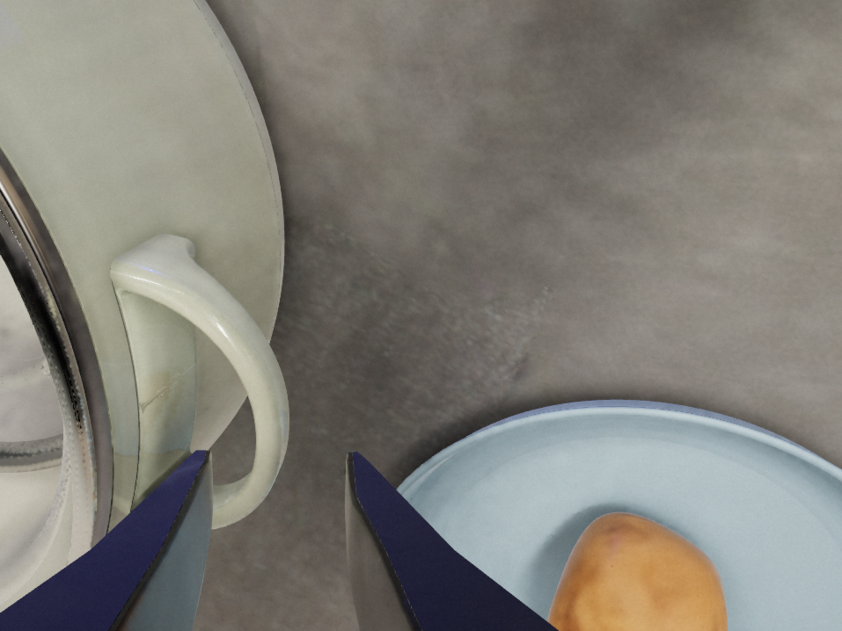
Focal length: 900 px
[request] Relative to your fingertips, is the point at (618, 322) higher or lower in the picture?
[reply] higher
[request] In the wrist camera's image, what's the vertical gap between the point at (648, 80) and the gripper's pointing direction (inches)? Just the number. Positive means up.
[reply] 1.2
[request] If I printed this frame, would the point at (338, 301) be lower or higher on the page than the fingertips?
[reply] higher
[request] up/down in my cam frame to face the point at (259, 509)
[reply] down
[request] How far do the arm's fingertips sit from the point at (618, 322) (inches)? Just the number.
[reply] 6.7
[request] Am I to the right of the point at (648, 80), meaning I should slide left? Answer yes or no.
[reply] no
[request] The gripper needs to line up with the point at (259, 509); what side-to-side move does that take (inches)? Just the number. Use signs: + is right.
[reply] -0.5
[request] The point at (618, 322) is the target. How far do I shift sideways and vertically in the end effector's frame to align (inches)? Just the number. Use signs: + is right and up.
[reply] (4.2, -1.9)
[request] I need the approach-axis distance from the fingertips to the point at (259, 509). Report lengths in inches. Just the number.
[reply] 6.1
